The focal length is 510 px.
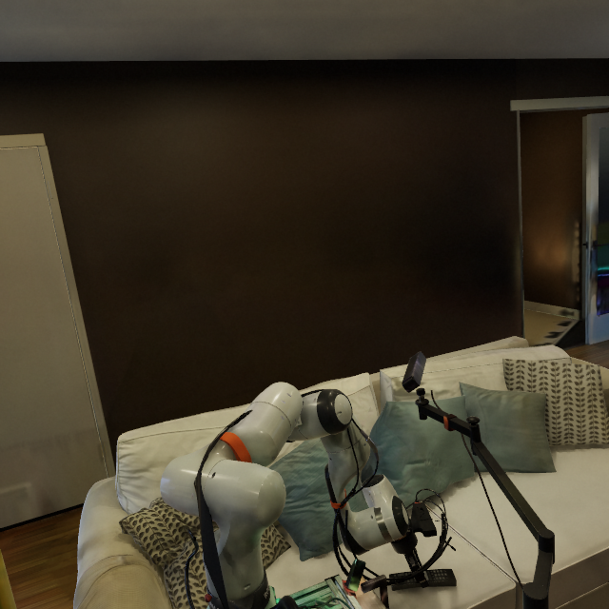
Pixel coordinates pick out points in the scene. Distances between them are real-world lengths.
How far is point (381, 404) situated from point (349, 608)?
1.243 meters

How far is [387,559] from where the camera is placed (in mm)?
1619

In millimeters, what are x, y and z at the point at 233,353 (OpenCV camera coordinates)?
(-447, 309, 3232)

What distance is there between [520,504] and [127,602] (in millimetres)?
1041

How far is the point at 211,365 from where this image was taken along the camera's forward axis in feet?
10.454

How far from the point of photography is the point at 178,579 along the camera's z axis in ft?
5.092

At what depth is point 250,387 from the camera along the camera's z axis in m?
3.315

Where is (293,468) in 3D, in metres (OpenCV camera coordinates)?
(-0.039, 0.583, 1.822)

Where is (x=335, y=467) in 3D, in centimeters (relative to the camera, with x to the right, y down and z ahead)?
(7.8, 41.1, 129.3)

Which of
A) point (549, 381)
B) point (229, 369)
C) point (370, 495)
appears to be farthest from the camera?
point (229, 369)

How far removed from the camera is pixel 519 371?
89.48 inches

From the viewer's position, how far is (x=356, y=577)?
1.140 m

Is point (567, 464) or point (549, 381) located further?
point (549, 381)

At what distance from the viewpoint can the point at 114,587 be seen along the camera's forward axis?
1384 mm

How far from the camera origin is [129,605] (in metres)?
1.325

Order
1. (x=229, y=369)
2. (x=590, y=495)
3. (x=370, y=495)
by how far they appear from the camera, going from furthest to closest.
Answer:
1. (x=229, y=369)
2. (x=590, y=495)
3. (x=370, y=495)

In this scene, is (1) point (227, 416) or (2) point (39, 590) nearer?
(1) point (227, 416)

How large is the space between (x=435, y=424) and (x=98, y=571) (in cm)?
121.3

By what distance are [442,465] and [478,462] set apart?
8.82 inches

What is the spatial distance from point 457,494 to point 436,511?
124mm

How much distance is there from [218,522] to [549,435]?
1698mm

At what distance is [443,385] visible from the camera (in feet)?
7.289

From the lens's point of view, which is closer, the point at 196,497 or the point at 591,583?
the point at 196,497
